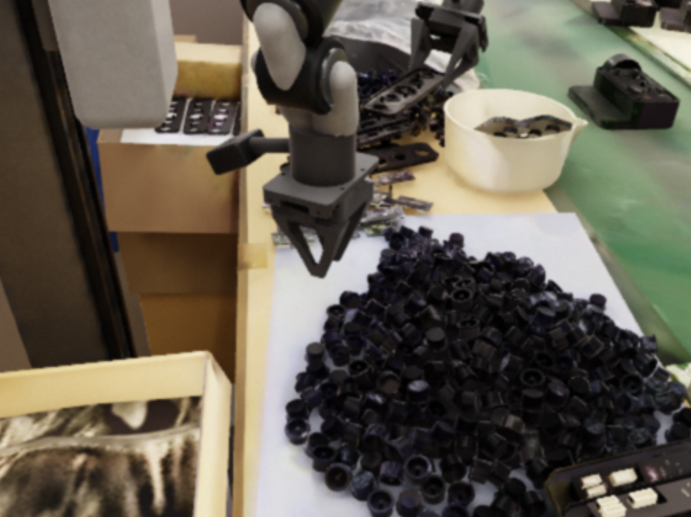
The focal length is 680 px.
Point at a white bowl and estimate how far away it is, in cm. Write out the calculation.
Position in the image: (509, 156)
Opposite edges: (444, 141), (574, 141)
Size in pixels = 574 - 444 = 130 px
Real size ≈ 17.3 cm
Distance from the camera = focal length · real size / size in pixels = 680 · 17.3 / 130 = 90.5 cm
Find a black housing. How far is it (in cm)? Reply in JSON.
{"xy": [630, 109], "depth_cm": 111.1}
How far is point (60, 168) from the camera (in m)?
0.77
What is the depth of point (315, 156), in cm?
55.8
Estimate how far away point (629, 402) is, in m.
0.58
